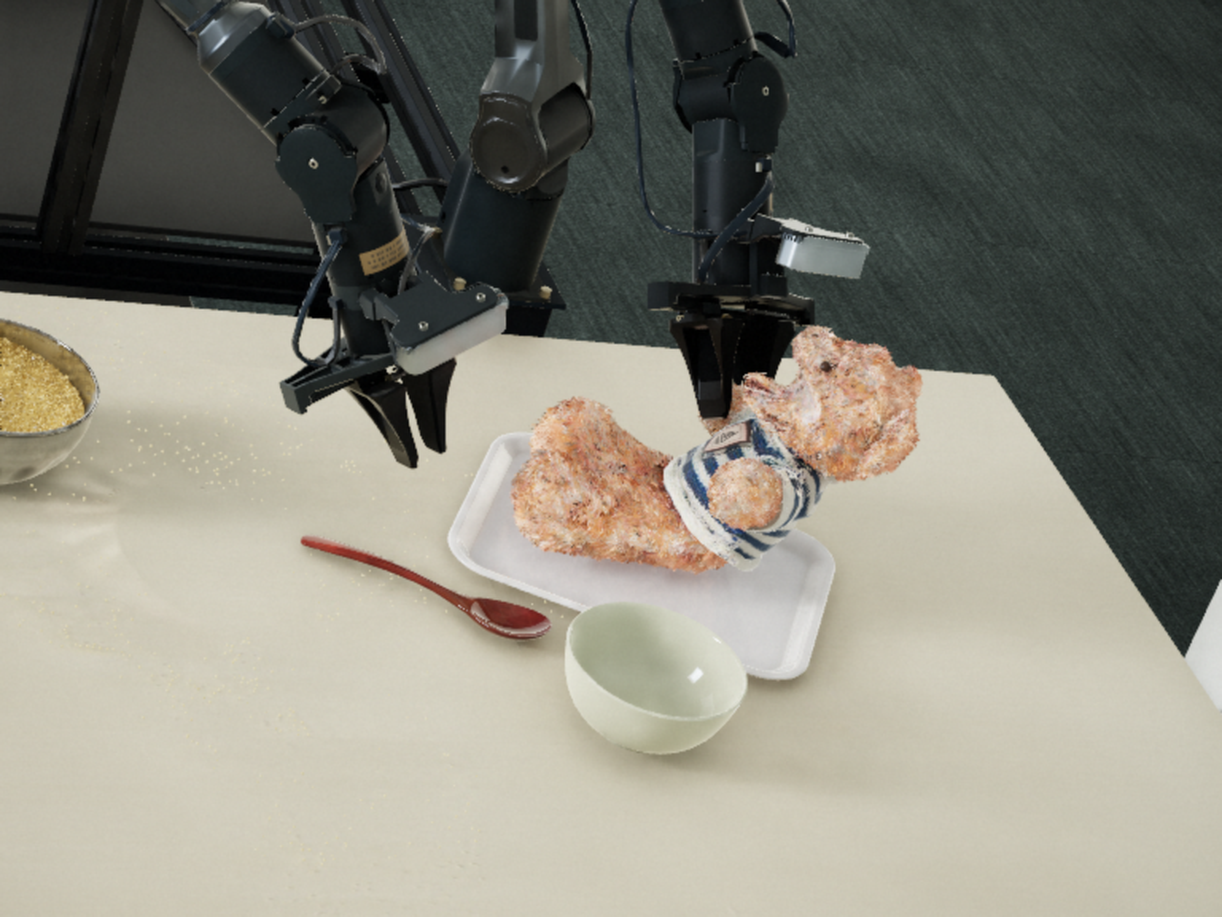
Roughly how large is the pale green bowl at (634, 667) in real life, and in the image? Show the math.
Actual span ≈ 12.1 cm
Edges: (566, 672), (747, 685)
Apparent span = √((747 - 566)² + (685 - 672)²) = 181 px
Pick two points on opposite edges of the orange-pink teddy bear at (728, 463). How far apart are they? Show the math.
Actual span ≈ 28.3 cm
Edges: (517, 526), (916, 408)
Apparent span = √((916 - 517)² + (526 - 408)²) = 416 px
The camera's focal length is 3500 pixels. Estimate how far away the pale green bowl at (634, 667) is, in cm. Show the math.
Distance from the camera = focal length · actual span / apparent span = 3500 · 12.1 / 181 = 234.0 cm
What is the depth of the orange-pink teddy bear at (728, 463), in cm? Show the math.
Distance from the camera = focal length · actual span / apparent span = 3500 · 28.3 / 416 = 238.1 cm
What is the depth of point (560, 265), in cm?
436.9
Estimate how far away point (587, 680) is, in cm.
222.2
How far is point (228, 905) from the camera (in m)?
2.027
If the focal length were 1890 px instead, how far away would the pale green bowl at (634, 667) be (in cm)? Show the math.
Distance from the camera = focal length · actual span / apparent span = 1890 · 12.1 / 181 = 126.3 cm
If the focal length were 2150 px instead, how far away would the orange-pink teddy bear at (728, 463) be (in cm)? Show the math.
Distance from the camera = focal length · actual span / apparent span = 2150 · 28.3 / 416 = 146.3 cm
